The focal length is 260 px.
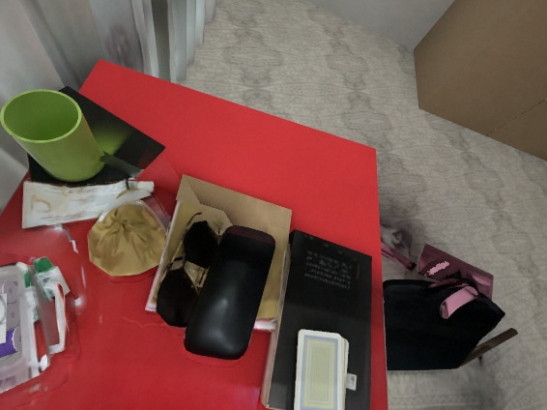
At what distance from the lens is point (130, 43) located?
612 millimetres

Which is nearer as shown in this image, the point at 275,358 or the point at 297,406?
the point at 297,406

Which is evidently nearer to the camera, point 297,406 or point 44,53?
point 297,406

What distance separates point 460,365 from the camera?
3.106ft

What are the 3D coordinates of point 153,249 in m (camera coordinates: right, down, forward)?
(-0.148, 0.056, 0.320)

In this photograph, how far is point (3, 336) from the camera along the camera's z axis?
226 millimetres

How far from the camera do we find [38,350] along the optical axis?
22.7 cm

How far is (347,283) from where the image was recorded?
15.09 inches

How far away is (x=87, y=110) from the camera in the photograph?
392 millimetres

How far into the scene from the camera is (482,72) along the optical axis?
51.78 inches

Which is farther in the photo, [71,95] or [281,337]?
[71,95]

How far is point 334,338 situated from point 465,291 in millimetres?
610

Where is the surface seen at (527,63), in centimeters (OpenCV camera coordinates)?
(118.4, -65.9, 124.7)

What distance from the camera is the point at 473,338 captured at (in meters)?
0.909

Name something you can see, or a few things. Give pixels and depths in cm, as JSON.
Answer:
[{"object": "black glasses case", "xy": [211, 336], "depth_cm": 28.4}, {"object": "thick black book", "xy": [331, 297], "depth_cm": 36.8}, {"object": "dark sunglasses", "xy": [179, 310], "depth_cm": 30.1}, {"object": "gold pouch", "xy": [129, 238], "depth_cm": 31.4}]

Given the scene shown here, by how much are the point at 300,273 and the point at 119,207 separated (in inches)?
9.78

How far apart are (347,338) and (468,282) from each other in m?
0.600

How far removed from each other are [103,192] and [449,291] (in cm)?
96.5
